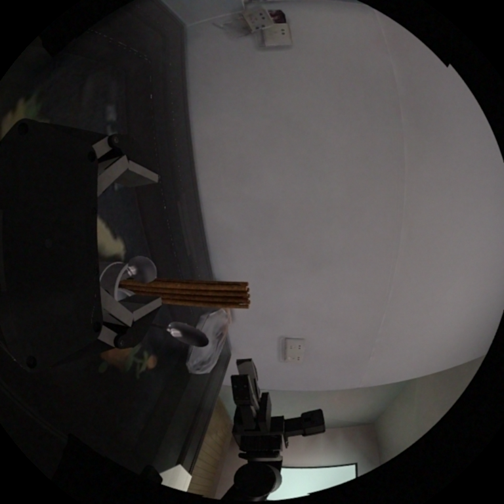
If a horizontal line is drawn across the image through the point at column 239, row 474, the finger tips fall above it.
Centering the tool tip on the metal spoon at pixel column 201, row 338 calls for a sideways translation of 15 mm right.
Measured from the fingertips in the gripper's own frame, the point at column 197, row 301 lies 15 mm right, 69 mm down and 64 mm forward.
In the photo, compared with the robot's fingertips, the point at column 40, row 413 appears lower.
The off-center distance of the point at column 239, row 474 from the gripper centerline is 53 mm right.
